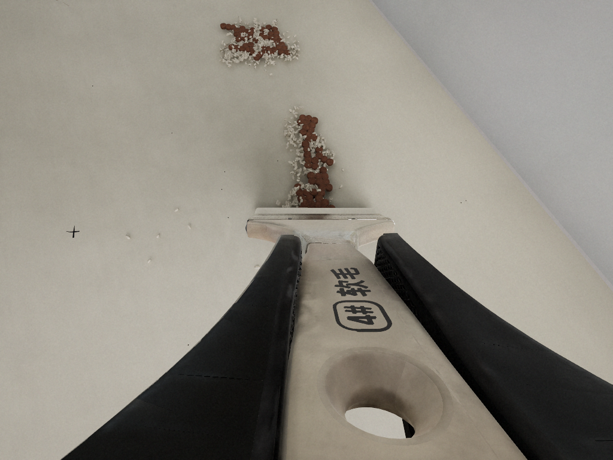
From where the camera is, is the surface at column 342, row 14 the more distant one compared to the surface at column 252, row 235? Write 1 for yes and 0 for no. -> 1
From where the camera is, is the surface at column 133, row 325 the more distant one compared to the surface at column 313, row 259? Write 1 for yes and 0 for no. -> 1
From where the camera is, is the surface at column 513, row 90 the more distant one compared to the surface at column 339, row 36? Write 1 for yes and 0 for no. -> 0
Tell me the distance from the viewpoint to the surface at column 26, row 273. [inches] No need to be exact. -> About 9 in
